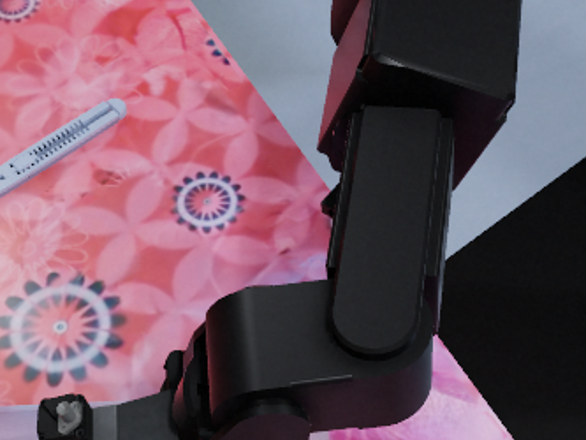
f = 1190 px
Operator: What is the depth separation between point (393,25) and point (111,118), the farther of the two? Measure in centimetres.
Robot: Approximately 40.7cm
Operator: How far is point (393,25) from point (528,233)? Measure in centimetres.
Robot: Approximately 104.4cm
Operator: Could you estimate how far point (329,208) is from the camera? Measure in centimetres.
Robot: Approximately 65.2cm
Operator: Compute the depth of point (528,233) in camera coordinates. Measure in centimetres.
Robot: Approximately 163.8cm
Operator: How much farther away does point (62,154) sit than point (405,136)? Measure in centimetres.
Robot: Approximately 39.2cm
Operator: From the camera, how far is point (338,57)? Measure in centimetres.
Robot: Approximately 71.3cm
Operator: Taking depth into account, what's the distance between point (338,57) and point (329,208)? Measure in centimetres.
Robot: Approximately 11.0cm
